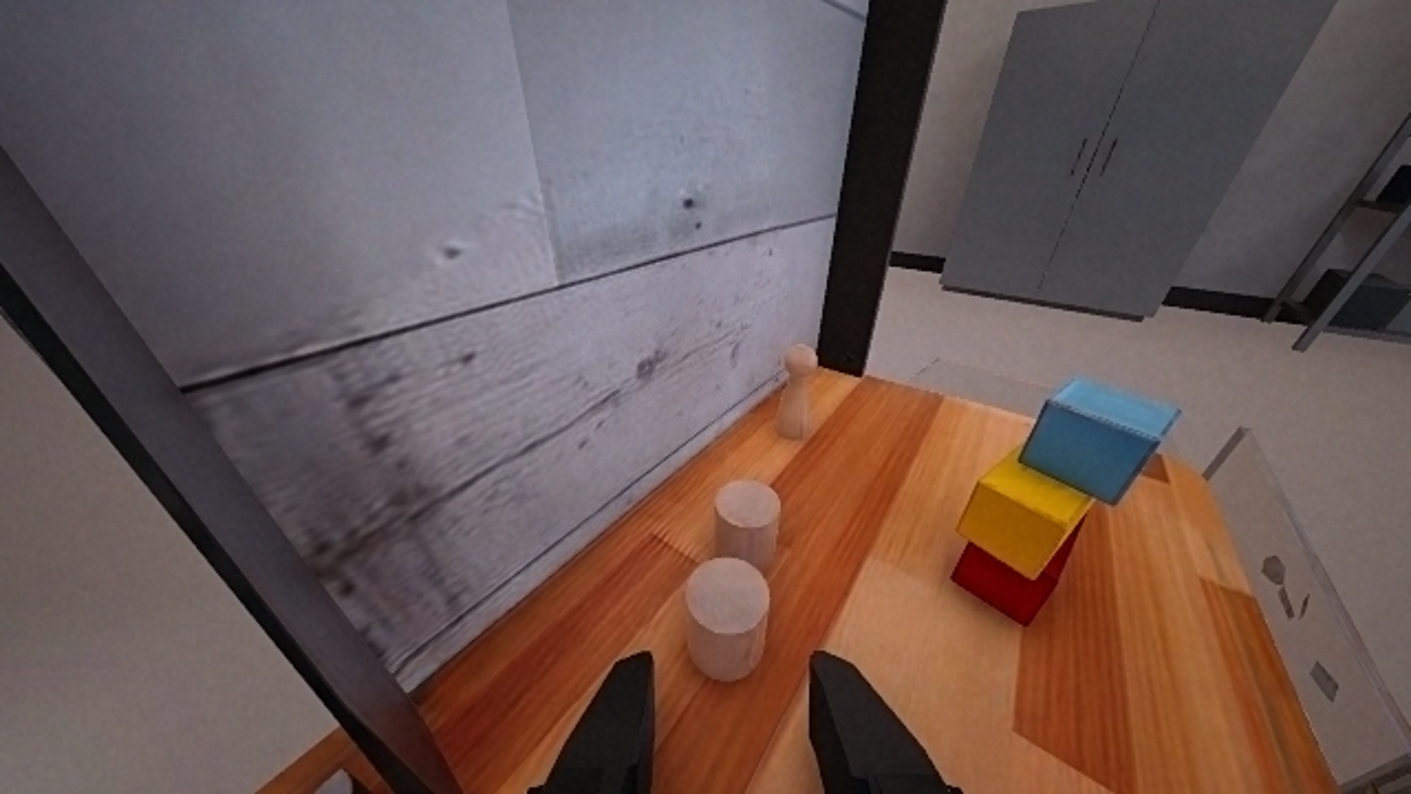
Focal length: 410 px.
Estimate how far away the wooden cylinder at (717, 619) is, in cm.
13.8
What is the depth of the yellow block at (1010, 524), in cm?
14.9
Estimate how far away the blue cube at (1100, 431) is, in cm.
14.9
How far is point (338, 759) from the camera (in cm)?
12.9
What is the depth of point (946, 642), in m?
0.159
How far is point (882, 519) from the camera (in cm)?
21.2
